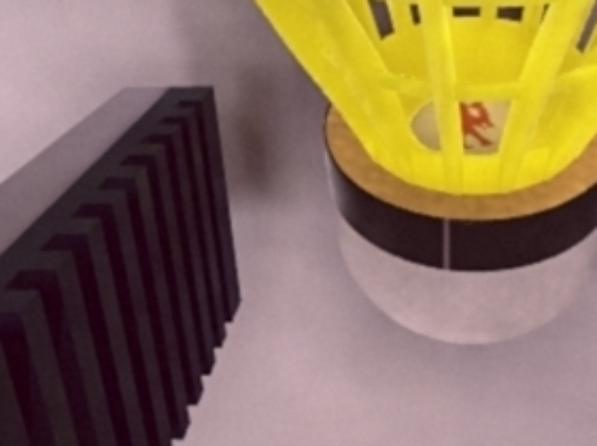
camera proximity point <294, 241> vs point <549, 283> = point <549, 283>
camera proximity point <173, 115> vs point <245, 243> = point <173, 115>
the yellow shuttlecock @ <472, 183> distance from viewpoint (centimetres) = 6
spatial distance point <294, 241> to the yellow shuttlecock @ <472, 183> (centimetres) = 4
